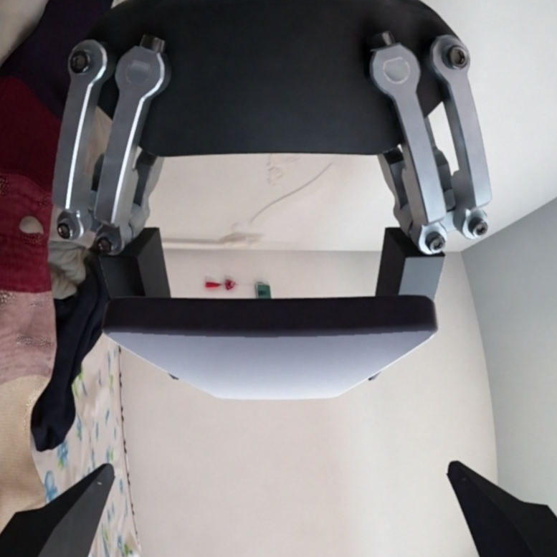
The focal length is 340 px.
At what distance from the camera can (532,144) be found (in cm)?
97.2

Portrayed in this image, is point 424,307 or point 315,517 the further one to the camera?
point 315,517

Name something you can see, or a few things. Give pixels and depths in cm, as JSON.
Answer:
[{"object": "phone", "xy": [320, 360], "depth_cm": 8.7}]

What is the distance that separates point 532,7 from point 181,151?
0.903 meters

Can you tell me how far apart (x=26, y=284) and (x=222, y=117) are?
256 millimetres

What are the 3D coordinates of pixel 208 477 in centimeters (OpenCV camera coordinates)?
(-30.3, 88.0, 129.7)

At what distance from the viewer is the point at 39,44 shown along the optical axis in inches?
8.39

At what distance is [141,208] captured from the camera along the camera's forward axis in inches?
3.77

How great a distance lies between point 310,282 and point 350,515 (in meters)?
1.269

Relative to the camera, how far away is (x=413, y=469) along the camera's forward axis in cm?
161.6

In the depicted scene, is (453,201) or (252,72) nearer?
(252,72)

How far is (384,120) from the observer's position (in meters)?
0.066

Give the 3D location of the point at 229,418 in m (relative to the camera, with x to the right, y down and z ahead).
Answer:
(-0.217, 0.625, 1.413)

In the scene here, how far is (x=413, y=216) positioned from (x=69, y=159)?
0.088 metres

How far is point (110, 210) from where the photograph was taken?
71 millimetres

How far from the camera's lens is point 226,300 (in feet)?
0.215

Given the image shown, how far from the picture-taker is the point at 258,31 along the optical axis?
0.184 feet

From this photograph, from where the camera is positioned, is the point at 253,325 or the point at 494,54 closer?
the point at 253,325
